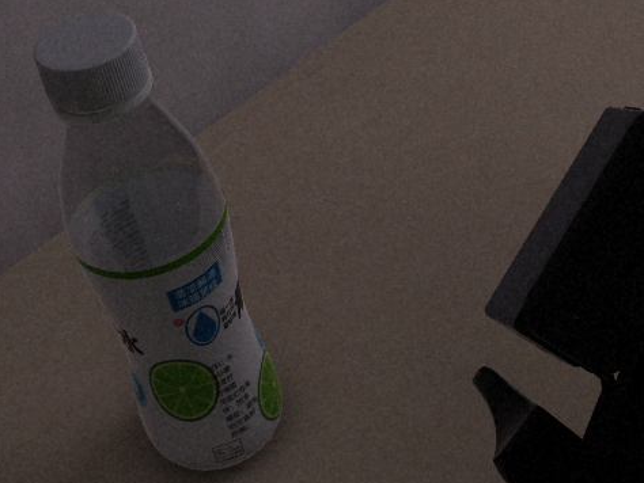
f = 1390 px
Q1. Tell me how far into the scene the clear bottle @ 133,215 sits, measured from the camera.
A1. about 0.549 m

Q2. Is the surface at 3,356 further back in the scene than the white bottle cap @ 71,48? True or false?
A2. true

Q3. Camera distance of the surface at 315,243?
A3. about 0.764 m

Q4. Check which of the surface at 563,128 and the surface at 636,162 is farther from the camera.
A4. the surface at 563,128

